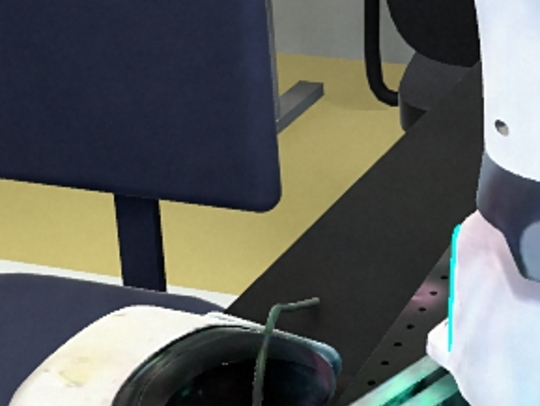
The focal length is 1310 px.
Question: How far does point (436, 242) lie from the point of view of this shot?
Answer: 3.4 ft

Question: Where along the depth axis is point (159, 188), counting from the camera?
Answer: 5.2 ft

Question: What's the depth to point (426, 8)?
Answer: 6.6 ft

Question: what is distance between point (159, 188) and point (488, 184)
Answer: 3.2 ft

Question: Estimate how far point (6, 152) lies from point (436, 242) in the physical scene.
Answer: 2.6 ft

Question: Range to point (488, 184)?
Answer: 2.2 ft

